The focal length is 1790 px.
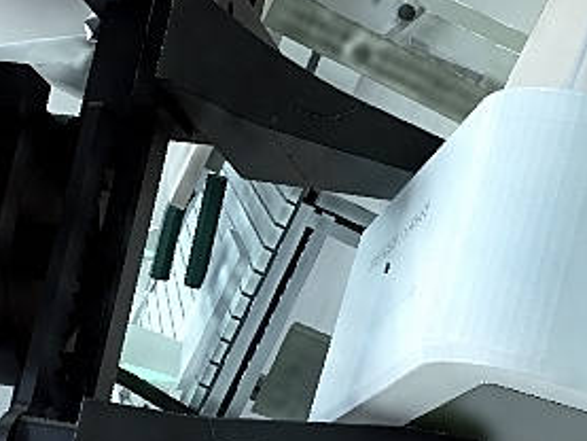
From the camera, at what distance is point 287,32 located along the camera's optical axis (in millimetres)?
2039

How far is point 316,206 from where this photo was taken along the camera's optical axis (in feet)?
6.873

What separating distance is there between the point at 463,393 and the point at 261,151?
9.2cm

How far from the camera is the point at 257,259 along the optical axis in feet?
6.874

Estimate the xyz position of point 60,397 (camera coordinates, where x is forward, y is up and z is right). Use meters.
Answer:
(0.355, -0.035, -0.046)

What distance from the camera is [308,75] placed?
1.159ft

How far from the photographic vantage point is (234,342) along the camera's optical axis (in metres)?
2.110

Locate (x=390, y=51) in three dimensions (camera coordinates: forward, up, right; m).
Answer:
(2.053, 0.192, 0.111)

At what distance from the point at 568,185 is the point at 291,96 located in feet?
0.289

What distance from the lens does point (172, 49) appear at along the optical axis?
1.130 ft

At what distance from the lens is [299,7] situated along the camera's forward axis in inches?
80.08

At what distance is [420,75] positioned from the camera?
2061mm

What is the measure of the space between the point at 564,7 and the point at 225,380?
135.3 centimetres

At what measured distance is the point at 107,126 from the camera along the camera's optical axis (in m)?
0.362

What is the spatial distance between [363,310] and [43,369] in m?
0.064

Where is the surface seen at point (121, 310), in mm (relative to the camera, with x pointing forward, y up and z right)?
(362, -18, -35)
